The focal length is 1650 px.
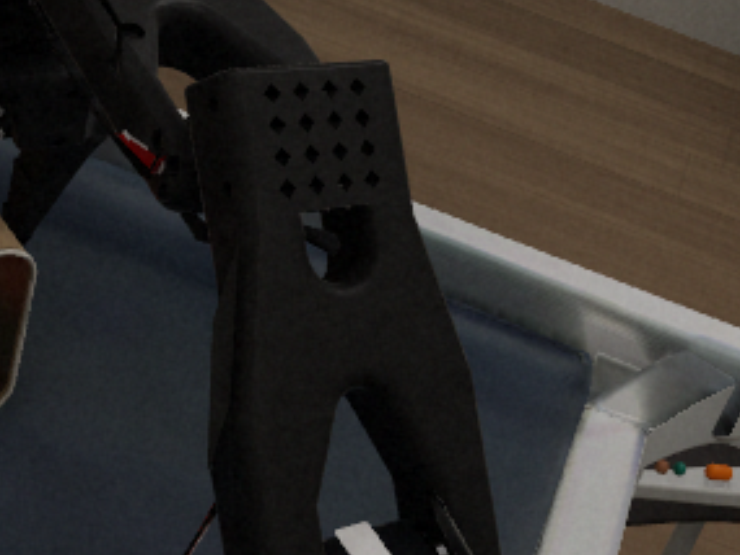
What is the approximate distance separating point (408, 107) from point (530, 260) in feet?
5.628

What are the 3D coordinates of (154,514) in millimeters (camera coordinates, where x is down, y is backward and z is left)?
(83, -574, 75)

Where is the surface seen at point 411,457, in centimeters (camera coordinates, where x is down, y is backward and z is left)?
(4.5, -41.4, -1.0)

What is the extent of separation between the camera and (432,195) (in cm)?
222.8

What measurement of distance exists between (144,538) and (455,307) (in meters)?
0.201

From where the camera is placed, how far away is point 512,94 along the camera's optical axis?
2533mm

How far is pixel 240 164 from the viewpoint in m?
0.390

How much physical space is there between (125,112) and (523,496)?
0.876 feet

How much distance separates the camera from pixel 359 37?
255.1cm

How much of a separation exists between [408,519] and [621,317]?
0.971ft

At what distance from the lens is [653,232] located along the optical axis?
2.306 m

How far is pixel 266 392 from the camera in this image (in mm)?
386

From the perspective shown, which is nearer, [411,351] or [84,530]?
[411,351]

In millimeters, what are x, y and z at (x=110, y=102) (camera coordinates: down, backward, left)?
(-46, -440, 69)

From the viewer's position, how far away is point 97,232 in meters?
0.700

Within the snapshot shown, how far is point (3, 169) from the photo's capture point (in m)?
0.715

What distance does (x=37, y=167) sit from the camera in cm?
58.3

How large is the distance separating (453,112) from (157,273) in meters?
1.777

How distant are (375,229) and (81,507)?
0.209 m

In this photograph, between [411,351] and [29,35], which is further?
[29,35]
